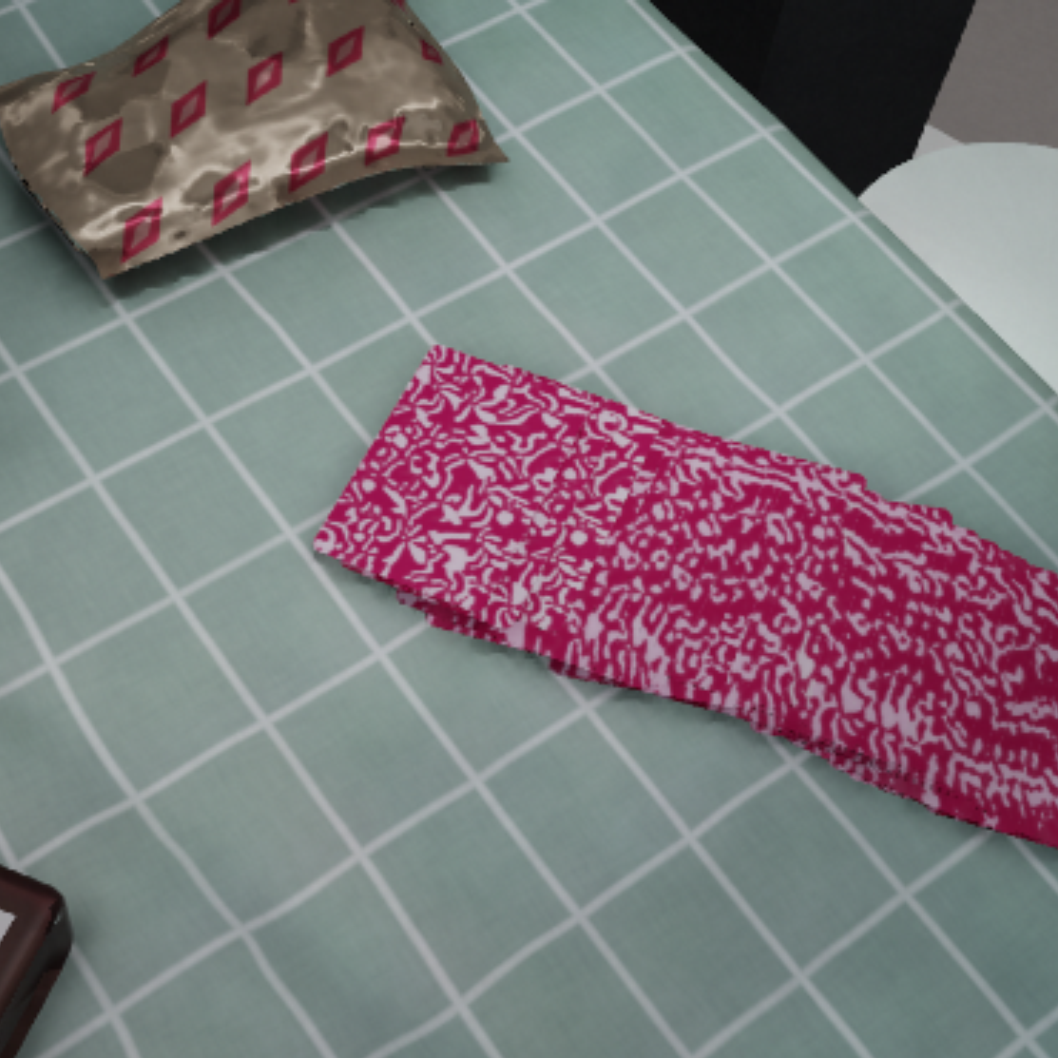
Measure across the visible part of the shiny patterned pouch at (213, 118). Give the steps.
Real size: about 15.1 cm
Endpoints: (17, 176), (447, 51)
Size in the image = sqrt((447 - 17)^2 + (176 - 51)^2) = 448 px
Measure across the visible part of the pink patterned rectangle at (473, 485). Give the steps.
Real size: about 5.6 cm
Endpoints: (376, 434), (532, 517)
Size in the image = sqrt((532 - 376)^2 + (517 - 434)^2) = 177 px
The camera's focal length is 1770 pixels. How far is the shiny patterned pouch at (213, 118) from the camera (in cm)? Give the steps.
Distance = focal length * real size / size in the image = 1770 * 15.1 / 448 = 59.7 cm
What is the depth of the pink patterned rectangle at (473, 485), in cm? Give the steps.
Distance = focal length * real size / size in the image = 1770 * 5.6 / 177 = 56.0 cm
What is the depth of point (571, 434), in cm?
54.6
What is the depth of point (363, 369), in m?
0.564
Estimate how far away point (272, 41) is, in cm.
58.4
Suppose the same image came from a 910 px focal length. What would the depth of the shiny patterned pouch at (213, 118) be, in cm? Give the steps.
Distance = focal length * real size / size in the image = 910 * 15.1 / 448 = 30.7 cm
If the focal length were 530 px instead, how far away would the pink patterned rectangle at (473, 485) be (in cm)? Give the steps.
Distance = focal length * real size / size in the image = 530 * 5.6 / 177 = 16.8 cm
